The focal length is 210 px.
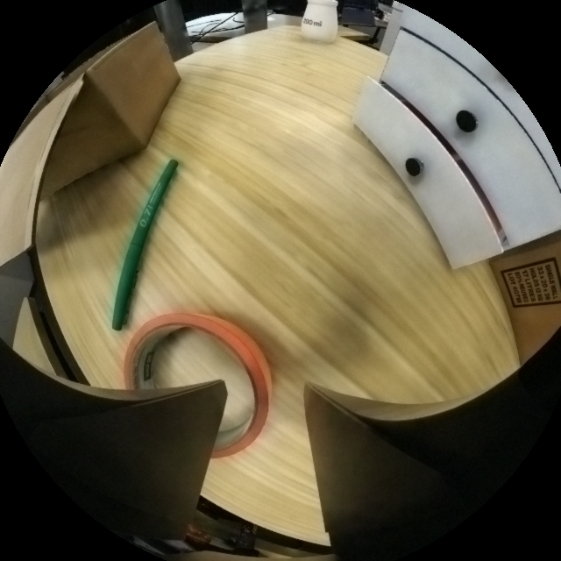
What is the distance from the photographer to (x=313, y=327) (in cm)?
12.4

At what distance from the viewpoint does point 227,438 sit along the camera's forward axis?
0.322 ft

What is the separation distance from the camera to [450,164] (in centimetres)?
8.7

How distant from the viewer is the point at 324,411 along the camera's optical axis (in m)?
0.05

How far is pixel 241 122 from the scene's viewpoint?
15.1 centimetres

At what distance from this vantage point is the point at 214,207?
5.36 inches

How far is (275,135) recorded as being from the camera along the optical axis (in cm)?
14.8

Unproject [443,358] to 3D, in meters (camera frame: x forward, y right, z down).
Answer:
(0.119, 0.126, 0.060)

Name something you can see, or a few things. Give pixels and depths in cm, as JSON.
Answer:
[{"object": "small brown cardboard box", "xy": [119, 126], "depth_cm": 10.8}]

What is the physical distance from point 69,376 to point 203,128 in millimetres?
381

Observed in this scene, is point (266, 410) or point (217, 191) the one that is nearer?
point (266, 410)

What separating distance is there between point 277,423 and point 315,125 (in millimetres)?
238

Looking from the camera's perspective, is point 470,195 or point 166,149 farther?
point 166,149

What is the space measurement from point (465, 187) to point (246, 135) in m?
0.17

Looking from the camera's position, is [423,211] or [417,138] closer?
[417,138]

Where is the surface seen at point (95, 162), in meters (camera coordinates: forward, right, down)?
(0.137, -0.201, -0.129)

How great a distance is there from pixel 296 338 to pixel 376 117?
0.18m

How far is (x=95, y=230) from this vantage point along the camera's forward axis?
0.14 m
